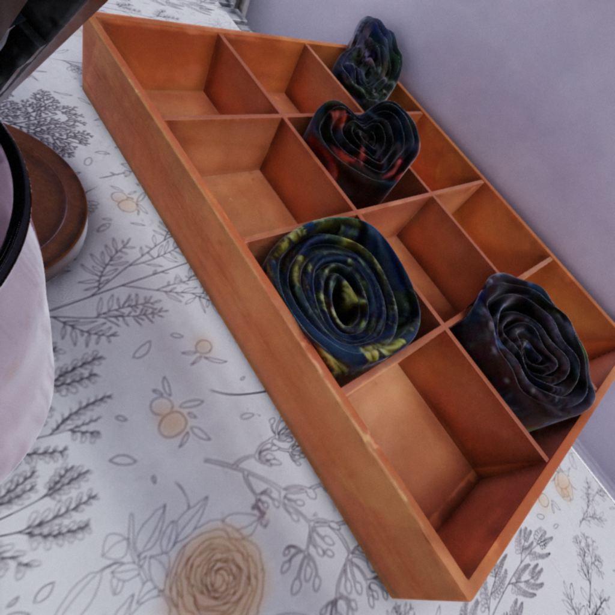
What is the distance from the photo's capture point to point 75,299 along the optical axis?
0.197 m

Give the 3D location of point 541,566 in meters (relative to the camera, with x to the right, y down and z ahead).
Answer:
(0.132, 0.147, 0.231)

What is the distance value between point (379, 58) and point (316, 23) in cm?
13.1

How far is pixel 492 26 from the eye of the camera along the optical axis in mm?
315

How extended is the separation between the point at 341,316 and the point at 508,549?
16.0 cm

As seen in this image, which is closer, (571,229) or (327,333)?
(327,333)

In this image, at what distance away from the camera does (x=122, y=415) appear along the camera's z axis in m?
0.180

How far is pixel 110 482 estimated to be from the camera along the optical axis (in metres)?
0.165

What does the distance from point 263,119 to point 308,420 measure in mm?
186

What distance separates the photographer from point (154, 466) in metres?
0.174

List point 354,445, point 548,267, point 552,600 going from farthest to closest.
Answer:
point 548,267, point 552,600, point 354,445

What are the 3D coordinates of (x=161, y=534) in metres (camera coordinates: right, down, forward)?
(-0.058, 0.090, 0.163)

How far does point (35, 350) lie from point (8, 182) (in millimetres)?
36

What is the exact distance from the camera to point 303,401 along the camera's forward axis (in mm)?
189

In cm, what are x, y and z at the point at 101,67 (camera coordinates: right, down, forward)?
(-12.0, -14.0, 23.9)

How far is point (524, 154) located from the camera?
1.069ft

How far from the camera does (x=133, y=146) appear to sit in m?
0.240

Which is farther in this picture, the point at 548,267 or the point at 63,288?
the point at 548,267

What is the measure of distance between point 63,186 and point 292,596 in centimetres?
22.3

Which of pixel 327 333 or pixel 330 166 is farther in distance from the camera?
pixel 330 166

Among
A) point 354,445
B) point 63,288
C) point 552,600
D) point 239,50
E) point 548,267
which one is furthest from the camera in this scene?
point 548,267

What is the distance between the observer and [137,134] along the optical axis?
0.758 feet

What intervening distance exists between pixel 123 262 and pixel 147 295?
0.023m
